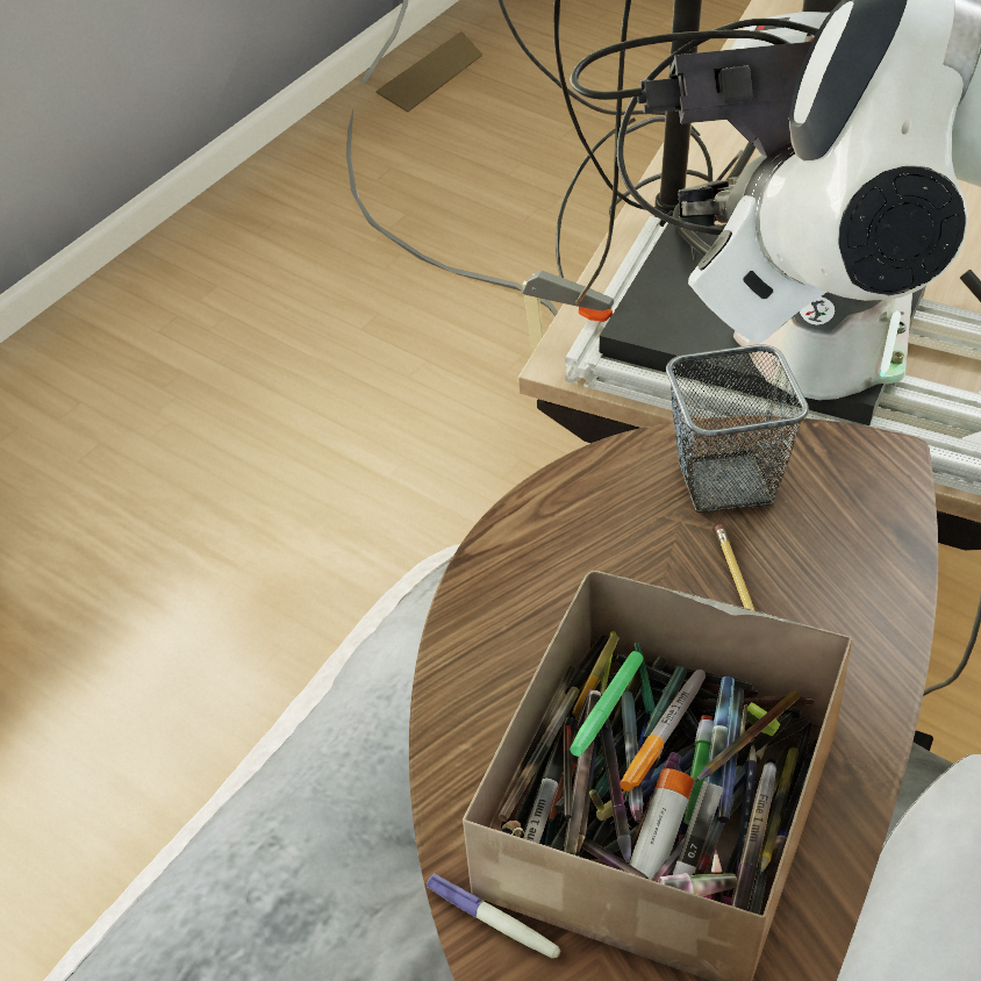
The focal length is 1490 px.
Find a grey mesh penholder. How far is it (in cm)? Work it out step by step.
Location: (717, 485)
Opposite edges: (731, 347), (753, 506)
Span in the image = √((753 − 731)² + (506 − 347)²) = 161 px
Real span ≈ 13.7 cm
Depth = focal length × real span / span in the image = 1490 × 13.7 / 161 = 126.8 cm
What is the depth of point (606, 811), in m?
1.04
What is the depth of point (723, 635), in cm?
109.2
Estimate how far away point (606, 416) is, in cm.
169.7
